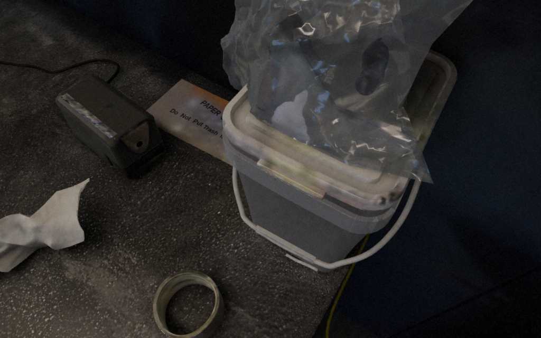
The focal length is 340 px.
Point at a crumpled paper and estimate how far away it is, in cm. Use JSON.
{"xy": [62, 228], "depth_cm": 46.6}
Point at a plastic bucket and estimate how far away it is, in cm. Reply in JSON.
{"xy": [326, 226], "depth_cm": 35.8}
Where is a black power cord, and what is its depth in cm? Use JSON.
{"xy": [76, 65], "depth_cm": 72.3}
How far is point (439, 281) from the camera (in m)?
0.756
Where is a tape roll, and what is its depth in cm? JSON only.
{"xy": [164, 296], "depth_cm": 44.6}
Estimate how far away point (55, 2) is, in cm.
86.1
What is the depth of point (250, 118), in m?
0.334
